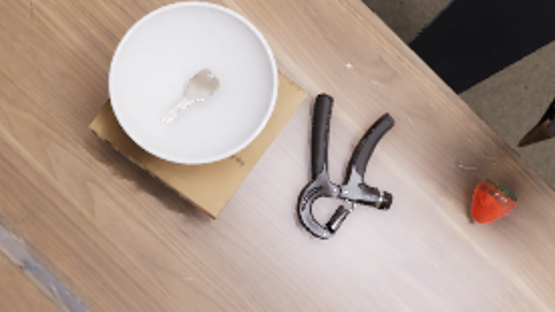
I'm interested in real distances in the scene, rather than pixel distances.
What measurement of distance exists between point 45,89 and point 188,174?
0.208 m

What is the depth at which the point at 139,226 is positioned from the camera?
628 mm

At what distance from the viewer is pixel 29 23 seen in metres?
0.644

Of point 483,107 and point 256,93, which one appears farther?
point 483,107

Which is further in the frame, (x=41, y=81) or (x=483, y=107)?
(x=483, y=107)

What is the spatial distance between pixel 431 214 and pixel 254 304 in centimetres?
22.3

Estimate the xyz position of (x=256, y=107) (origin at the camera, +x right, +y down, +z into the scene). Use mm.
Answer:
(-19, -43, 528)

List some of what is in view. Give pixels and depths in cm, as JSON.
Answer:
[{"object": "strawberry", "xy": [489, 200], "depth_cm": 63.7}, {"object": "white bowl", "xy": [137, 99], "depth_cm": 52.4}, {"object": "key", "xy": [202, 85], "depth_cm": 54.7}, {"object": "black hand grip trainer", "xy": [320, 141], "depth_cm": 63.9}]

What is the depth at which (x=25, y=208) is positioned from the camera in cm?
61.6

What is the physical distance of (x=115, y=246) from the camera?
0.622 meters

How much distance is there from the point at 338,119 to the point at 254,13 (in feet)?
0.509

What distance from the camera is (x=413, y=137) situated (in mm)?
677

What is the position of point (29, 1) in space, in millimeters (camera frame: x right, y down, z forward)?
(-277, -172, 647)

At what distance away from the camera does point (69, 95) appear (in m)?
0.638

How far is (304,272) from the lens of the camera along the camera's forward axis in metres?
0.642

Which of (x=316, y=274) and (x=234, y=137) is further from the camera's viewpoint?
(x=316, y=274)

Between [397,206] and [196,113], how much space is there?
0.844 feet

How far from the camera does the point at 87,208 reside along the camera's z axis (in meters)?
0.624
